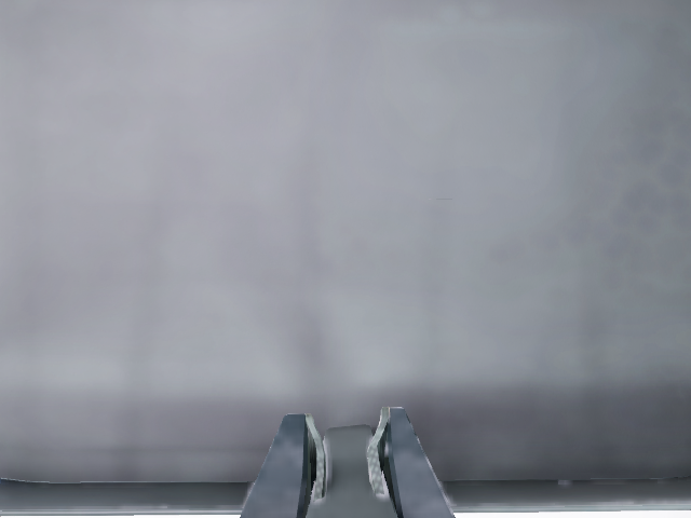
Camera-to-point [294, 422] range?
10.5 cm

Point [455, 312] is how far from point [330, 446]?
5.4 cm

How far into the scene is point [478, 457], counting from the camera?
17.0 cm

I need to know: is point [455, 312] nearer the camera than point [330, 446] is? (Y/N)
N

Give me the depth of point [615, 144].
18.1 cm

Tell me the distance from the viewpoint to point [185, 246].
17.7 cm

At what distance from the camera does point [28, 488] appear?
16.3 cm

